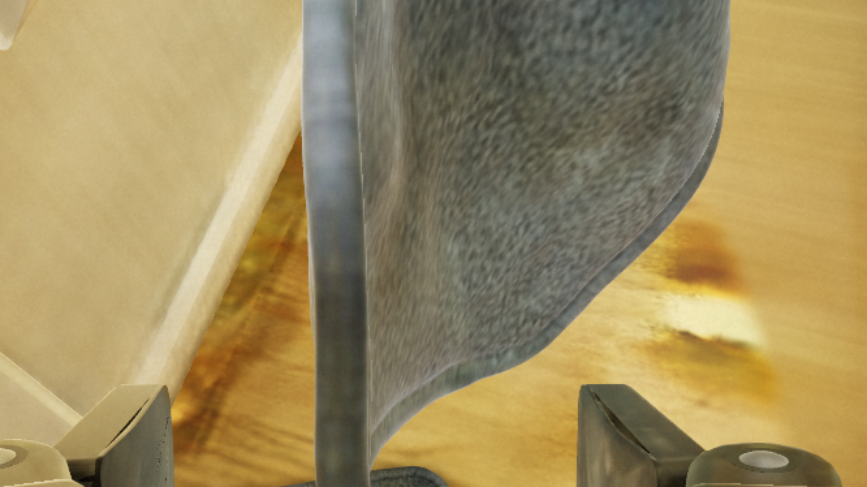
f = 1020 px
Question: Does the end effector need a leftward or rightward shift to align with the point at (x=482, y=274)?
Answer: right

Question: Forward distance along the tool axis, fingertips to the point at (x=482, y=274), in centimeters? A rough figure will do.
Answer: 11

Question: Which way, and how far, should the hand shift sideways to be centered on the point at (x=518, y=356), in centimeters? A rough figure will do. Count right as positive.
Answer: 4

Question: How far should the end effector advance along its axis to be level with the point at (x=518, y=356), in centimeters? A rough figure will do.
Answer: 15

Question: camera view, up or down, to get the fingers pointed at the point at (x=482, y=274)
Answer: up

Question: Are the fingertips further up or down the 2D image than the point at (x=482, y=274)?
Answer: down

